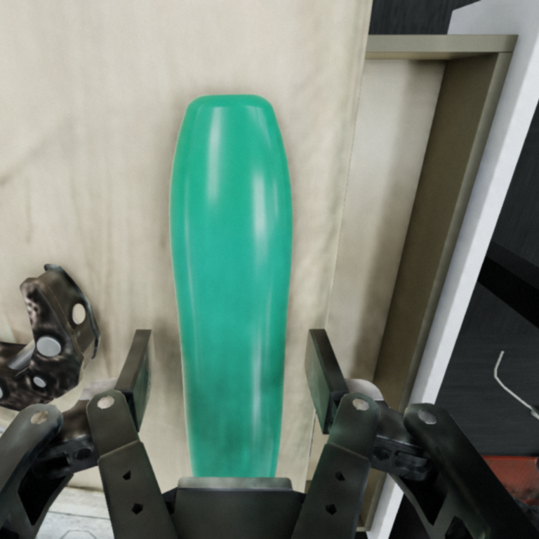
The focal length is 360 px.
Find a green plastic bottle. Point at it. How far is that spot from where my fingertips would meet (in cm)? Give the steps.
Where the fingertips would meet: at (231, 338), depth ≈ 16.6 cm
Green plastic bottle: at (240, 353), depth ≈ 14.1 cm
Forward = object depth - fingertip depth = 14.1 - 16.6 = -2.5 cm
Right of the fingertips ≈ 0.3 cm
Down from the fingertips ≈ 0.1 cm
Distance = √(forward² + right² + down²) = √((-2.5)² + 0.3² + 0.1²) = 2.5 cm
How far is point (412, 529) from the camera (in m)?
1.307
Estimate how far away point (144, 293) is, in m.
0.164
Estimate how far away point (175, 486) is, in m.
0.225
